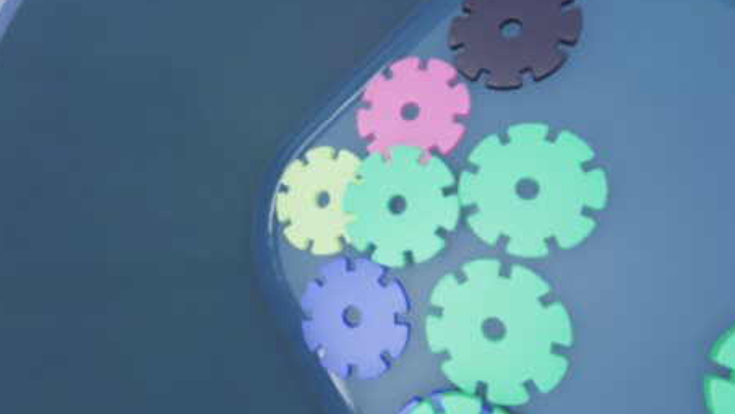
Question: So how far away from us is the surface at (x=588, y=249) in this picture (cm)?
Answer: 7.5 centimetres

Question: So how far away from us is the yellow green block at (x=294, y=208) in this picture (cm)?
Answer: 10.4 centimetres

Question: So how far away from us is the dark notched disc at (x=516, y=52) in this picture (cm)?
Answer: 8.4 centimetres

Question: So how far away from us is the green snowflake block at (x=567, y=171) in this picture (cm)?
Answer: 7.7 centimetres

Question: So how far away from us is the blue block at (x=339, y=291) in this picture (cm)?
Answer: 9.5 centimetres

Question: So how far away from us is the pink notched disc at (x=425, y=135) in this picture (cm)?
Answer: 9.1 centimetres

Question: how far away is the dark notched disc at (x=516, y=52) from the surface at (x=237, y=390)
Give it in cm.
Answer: 10.7 centimetres

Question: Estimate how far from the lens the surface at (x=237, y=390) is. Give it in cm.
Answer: 7.9 centimetres

